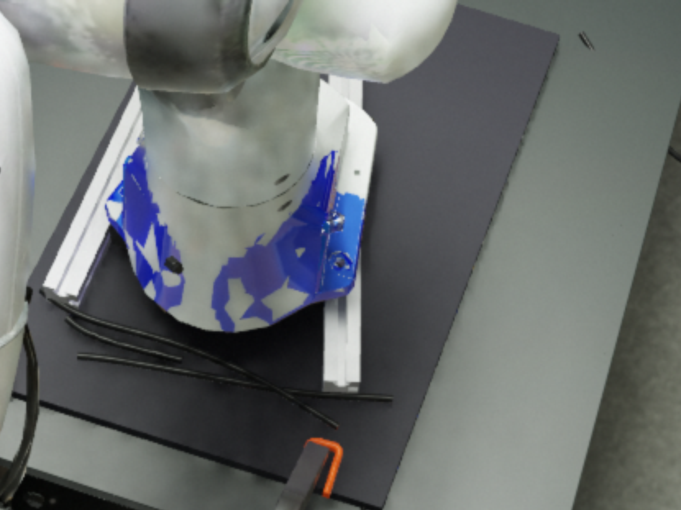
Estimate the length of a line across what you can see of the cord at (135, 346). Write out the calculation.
Real span ≈ 9.0 cm
Endpoints: (64, 321), (181, 363)
Apparent span = √((181 − 64)² + (363 − 321)²) = 124 px
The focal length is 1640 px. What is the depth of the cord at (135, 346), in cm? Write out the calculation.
Distance = focal length × real span ÷ apparent span = 1640 × 9.0 ÷ 124 = 119.0 cm
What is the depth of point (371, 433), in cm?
118.1
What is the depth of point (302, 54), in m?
0.863
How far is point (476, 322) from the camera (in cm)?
124.4
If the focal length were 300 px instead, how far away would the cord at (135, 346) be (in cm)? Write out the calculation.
Distance = focal length × real span ÷ apparent span = 300 × 9.0 ÷ 124 = 21.8 cm
